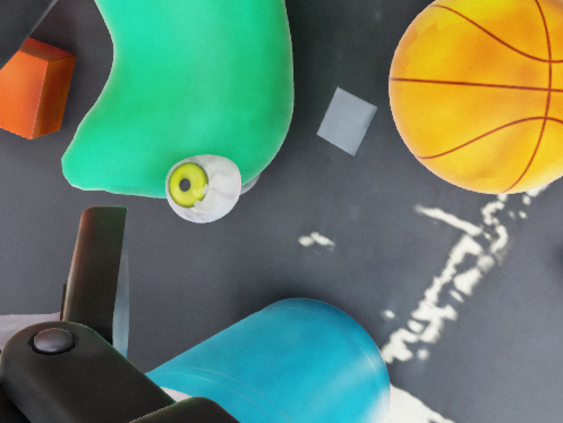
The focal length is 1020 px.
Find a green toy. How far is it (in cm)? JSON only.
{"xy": [162, 110], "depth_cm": 32.2}
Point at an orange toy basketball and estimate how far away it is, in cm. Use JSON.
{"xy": [497, 77], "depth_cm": 27.3}
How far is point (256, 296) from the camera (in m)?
0.389
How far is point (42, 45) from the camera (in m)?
0.409
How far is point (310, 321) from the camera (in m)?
0.352
